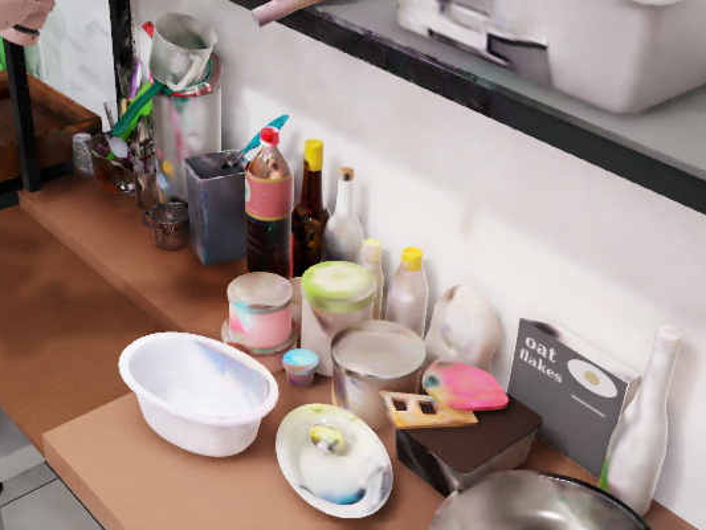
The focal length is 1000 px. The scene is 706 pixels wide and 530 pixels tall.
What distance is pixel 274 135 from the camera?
1.631 meters

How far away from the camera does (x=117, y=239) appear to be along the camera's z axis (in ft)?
6.051

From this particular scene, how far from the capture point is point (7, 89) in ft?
7.386

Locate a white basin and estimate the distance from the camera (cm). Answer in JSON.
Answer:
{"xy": [216, 411], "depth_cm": 146.0}

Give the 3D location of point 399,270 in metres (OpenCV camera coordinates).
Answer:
(0.070, 0.009, 1.524)

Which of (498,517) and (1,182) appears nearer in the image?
(498,517)

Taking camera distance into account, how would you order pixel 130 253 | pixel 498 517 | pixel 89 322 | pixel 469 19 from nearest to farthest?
pixel 469 19 → pixel 498 517 → pixel 89 322 → pixel 130 253

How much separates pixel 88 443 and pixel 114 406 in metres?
0.083

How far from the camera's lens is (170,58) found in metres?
1.671

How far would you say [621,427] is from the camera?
1.283 m

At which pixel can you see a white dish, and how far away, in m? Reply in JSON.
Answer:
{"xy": [358, 481], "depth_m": 1.360}

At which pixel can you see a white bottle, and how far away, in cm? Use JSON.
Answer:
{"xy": [633, 444], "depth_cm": 127.1}

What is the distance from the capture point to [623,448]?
4.207ft

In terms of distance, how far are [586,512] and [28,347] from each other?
0.905 meters

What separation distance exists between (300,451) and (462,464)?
240 mm

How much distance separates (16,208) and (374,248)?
2.681 feet

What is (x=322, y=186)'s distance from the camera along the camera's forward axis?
1.631 metres

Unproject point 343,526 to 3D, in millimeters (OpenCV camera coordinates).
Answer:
(-12, 337, 1293)

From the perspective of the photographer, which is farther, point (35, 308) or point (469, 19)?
point (35, 308)

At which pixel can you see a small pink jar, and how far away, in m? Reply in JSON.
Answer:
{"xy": [264, 337], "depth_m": 1.507}

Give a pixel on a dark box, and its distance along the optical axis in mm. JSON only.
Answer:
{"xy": [417, 461], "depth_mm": 1356}

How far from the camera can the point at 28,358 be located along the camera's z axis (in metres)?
1.596
